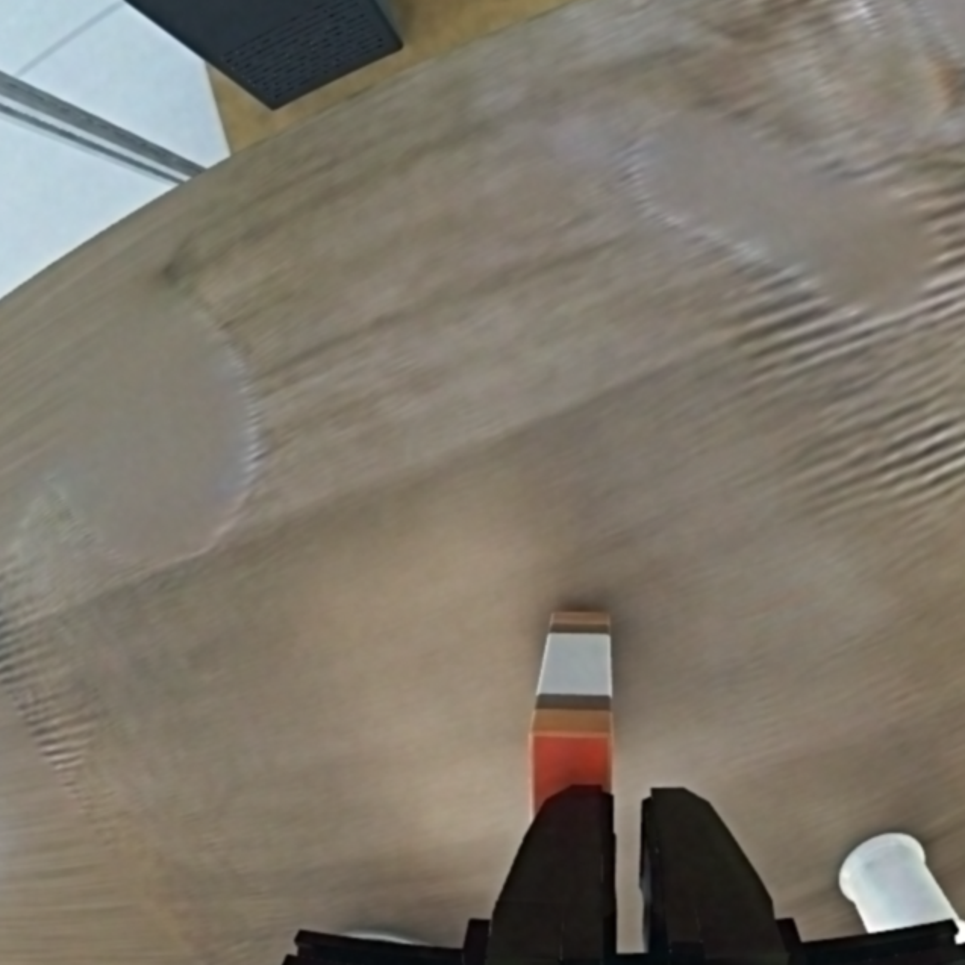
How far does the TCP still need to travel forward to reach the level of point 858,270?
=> 3.0 inches
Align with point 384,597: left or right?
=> left
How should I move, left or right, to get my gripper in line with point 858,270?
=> right
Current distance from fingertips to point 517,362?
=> 4.7 inches
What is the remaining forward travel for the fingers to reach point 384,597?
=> 3.0 inches
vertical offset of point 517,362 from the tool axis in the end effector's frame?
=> up: 3.4 inches
